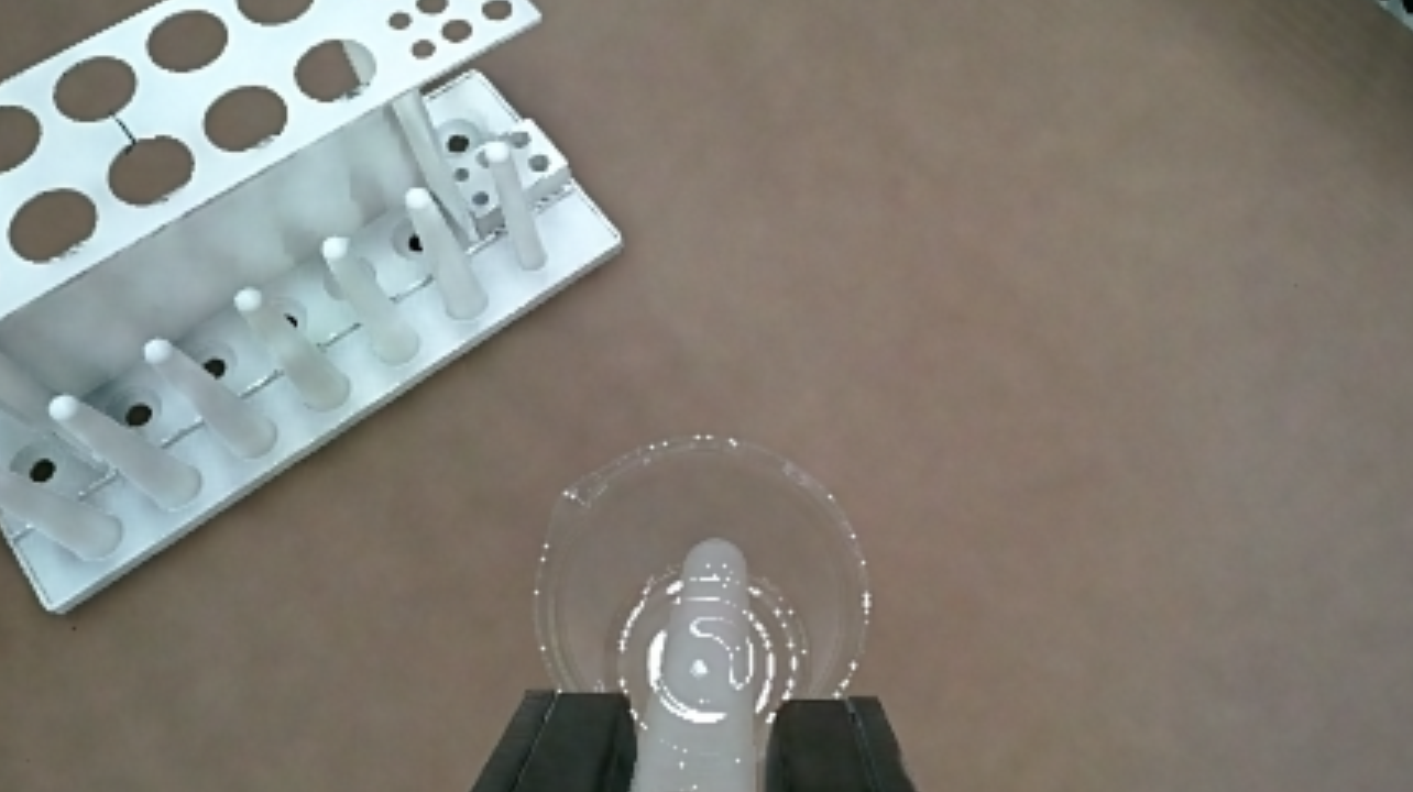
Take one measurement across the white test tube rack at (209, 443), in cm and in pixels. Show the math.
Real span ≈ 14.1 cm
Edges: (63, 49), (286, 468)
Apparent span = √((286 - 63)² + (468 - 49)²) = 475 px
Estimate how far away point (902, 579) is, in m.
0.346
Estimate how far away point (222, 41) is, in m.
0.431
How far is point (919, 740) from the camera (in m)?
0.327
